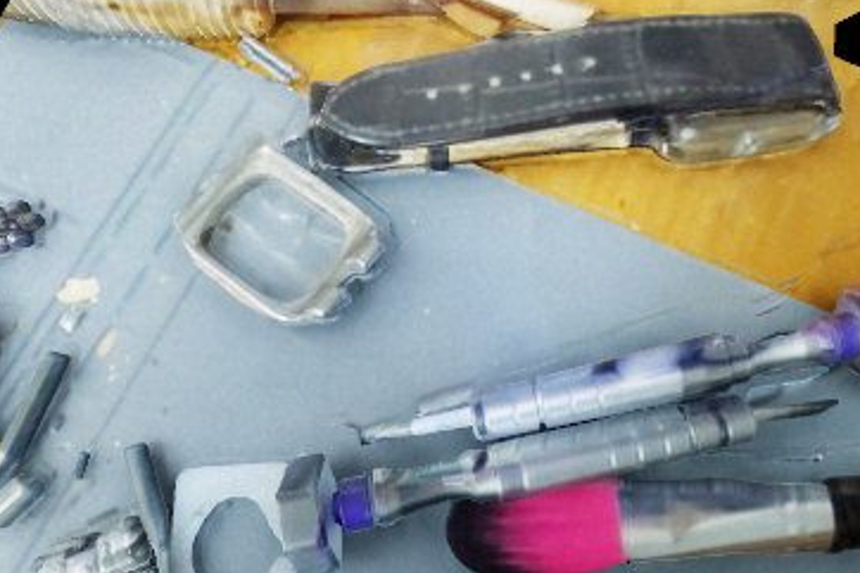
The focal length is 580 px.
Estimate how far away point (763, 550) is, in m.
0.107
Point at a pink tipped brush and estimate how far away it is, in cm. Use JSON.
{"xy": [478, 536], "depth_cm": 10.8}
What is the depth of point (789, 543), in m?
0.105
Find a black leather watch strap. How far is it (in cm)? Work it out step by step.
Position in the image: (459, 112)
Edges: (309, 102), (836, 83)
Size in the image = sqrt((836 - 309)^2 + (102 - 83)^2) = 527 px
Real size ≈ 11.4 cm
Depth = focal length * real size / size in the image = 580 * 11.4 / 527 = 12.5 cm
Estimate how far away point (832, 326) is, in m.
0.113
